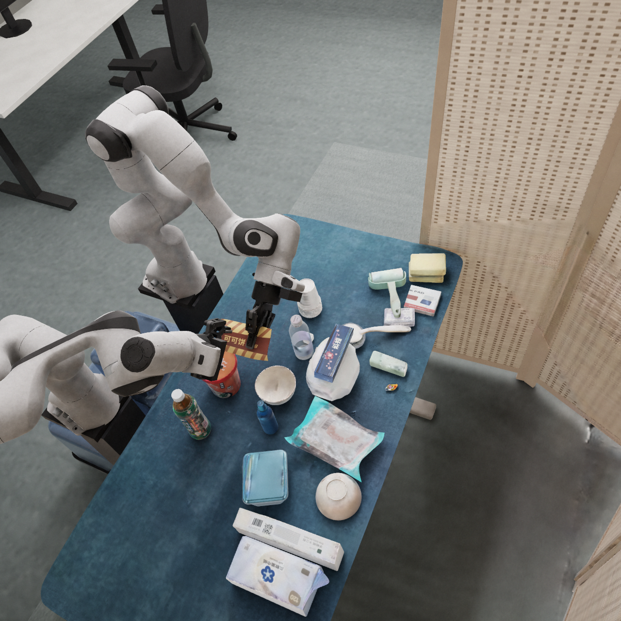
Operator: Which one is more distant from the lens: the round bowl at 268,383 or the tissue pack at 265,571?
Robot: round bowl
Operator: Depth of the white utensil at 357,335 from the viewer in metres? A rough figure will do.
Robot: 1.7
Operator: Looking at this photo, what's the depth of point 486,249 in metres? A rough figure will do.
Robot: 1.9
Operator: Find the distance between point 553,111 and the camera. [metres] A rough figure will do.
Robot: 1.4
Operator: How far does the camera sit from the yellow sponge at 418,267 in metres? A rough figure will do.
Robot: 1.8
